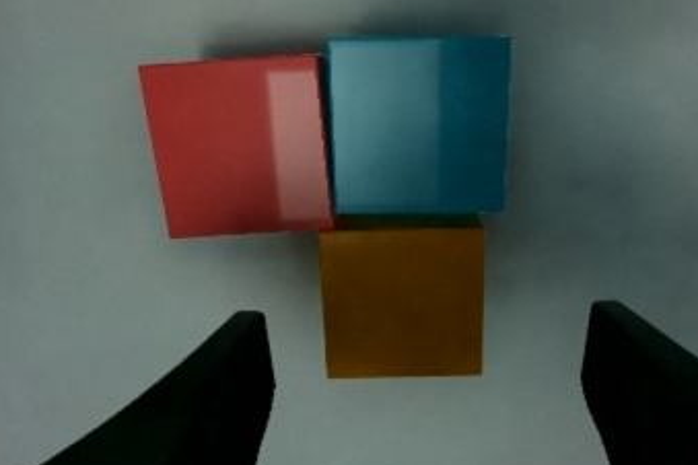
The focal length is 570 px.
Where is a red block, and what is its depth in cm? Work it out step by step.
Pixel: (213, 180)
Edge pixels: (232, 60), (244, 234)
Apparent size = √((244 - 232)² + (234 - 60)²) = 174 px
Physical size ≈ 4.0 cm
Distance = focal length · physical size / apparent size = 570 · 4.0 / 174 = 13.1 cm
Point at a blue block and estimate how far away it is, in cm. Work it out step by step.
Pixel: (449, 147)
Edge pixels: (331, 124), (508, 124)
Apparent size = 508 - 331 = 177 px
Physical size ≈ 4.0 cm
Distance = focal length · physical size / apparent size = 570 · 4.0 / 177 = 12.9 cm
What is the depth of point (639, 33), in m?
0.161
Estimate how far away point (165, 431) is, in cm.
8.0
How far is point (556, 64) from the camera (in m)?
0.163
